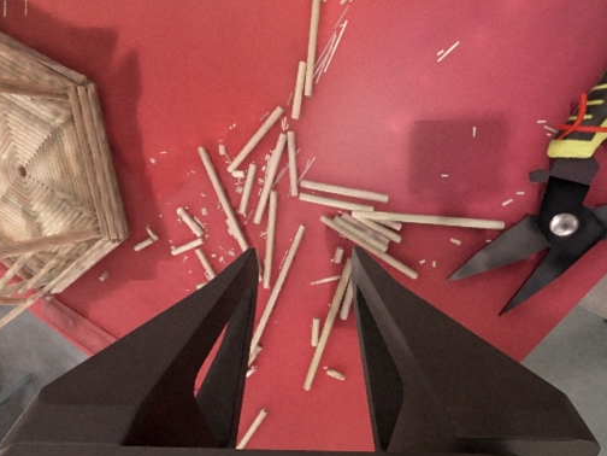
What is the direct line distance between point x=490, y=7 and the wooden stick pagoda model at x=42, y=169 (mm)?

About 345mm, straight-line.

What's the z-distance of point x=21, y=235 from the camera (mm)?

The depth is 289mm.

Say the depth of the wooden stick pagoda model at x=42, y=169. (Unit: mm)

That's 257mm.

